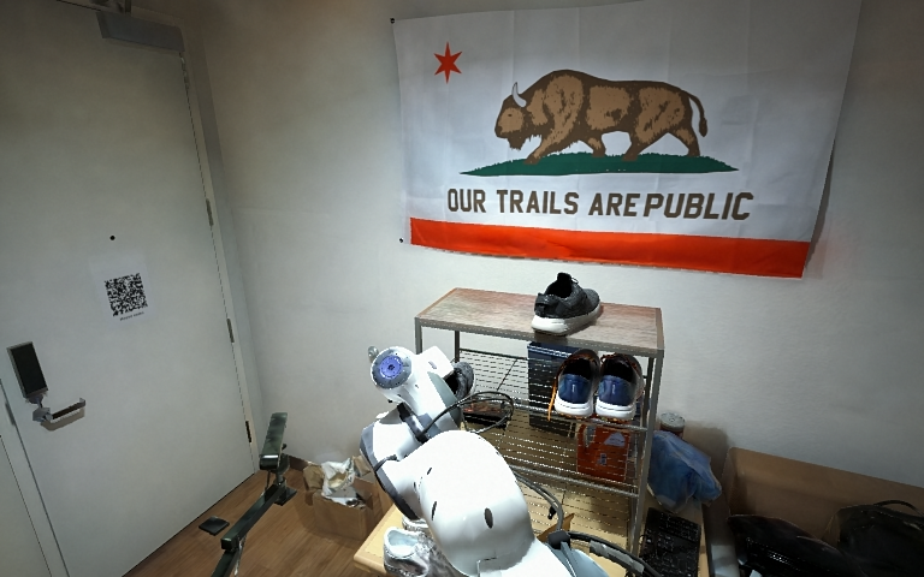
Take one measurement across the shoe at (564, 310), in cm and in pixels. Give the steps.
True size ≈ 12.2 cm
Endpoints: (545, 291), (579, 325)
Size in pixels = √((579 - 545)² + (325 - 291)²) = 48 px
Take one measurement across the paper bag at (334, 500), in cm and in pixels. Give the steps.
True size ≈ 29.6 cm
Endpoints: (312, 502), (371, 497)
Size in pixels = √((371 - 312)² + (502 - 497)²) = 59 px
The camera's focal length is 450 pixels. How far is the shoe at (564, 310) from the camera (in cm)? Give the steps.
Depth = focal length · true size / size in pixels = 450 · 12.2 / 48 = 114.4 cm
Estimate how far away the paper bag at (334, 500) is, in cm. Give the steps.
Depth = focal length · true size / size in pixels = 450 · 29.6 / 59 = 225.8 cm
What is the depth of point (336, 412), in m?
2.451
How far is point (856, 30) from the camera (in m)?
1.202
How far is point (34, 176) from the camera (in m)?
1.614
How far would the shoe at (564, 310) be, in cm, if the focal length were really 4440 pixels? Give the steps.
Depth = focal length · true size / size in pixels = 4440 · 12.2 / 48 = 1128.5 cm
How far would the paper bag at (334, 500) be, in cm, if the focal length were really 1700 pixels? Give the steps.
Depth = focal length · true size / size in pixels = 1700 · 29.6 / 59 = 852.9 cm
